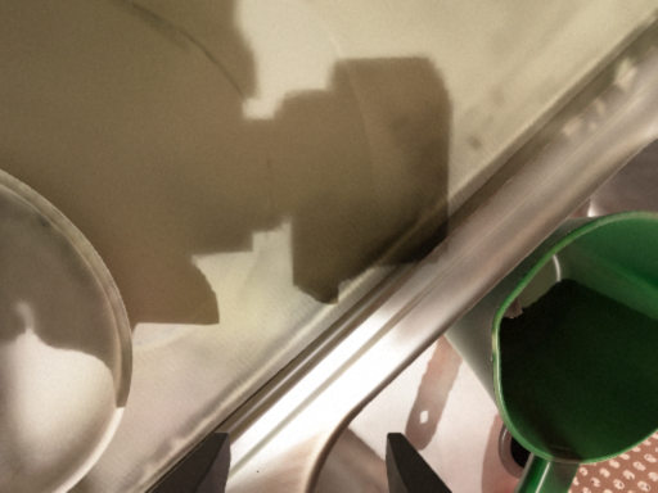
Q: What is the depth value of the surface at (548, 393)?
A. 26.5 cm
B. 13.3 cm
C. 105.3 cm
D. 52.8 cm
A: A
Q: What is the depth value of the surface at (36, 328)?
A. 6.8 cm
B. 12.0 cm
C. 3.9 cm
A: B
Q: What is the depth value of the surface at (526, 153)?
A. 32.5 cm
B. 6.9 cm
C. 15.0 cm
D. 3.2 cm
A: C
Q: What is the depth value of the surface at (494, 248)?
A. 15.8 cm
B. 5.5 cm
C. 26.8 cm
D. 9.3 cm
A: A
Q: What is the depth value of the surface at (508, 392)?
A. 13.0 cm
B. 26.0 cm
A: B
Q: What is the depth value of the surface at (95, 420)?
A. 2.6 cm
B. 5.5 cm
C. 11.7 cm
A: C
